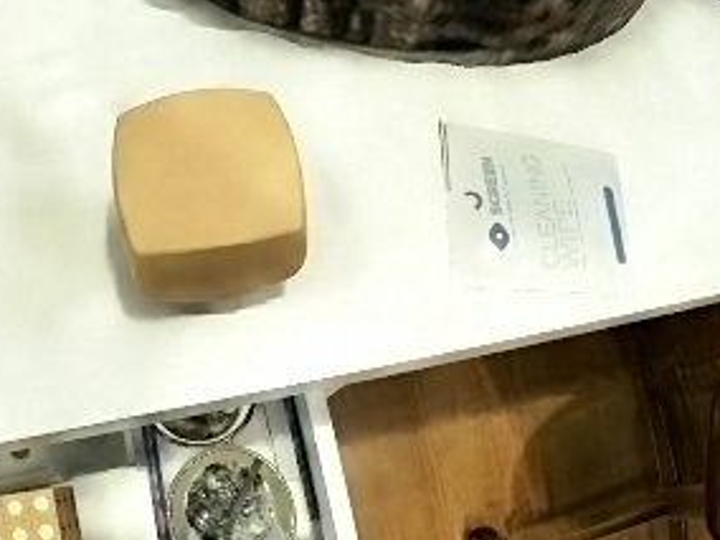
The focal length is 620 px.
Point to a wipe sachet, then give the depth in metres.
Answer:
(520,221), 0.232 metres

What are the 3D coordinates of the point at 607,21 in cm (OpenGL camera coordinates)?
(11.8, 11.7, -26.1)

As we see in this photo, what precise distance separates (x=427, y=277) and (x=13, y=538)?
0.30 m

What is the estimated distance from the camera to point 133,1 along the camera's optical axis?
0.23m

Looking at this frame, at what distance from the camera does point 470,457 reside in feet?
3.17

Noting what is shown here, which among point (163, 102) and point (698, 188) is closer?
point (163, 102)

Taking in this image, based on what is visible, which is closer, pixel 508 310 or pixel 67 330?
pixel 67 330

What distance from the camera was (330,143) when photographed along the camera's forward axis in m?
0.23

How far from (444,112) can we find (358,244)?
7.1 centimetres

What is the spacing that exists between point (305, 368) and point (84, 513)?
28.8 centimetres

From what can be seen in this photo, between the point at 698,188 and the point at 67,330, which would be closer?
the point at 67,330

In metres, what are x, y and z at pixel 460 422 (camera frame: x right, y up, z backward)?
(0.168, -0.241, -0.982)

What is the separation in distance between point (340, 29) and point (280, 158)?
3.86 inches

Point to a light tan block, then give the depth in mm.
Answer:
(201,201), 153 mm

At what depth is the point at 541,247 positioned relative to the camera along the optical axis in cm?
23.1

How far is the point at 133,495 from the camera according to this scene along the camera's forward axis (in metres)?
0.39

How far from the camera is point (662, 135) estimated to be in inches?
10.75

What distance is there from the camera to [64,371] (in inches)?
7.14

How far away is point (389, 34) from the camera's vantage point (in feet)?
0.77
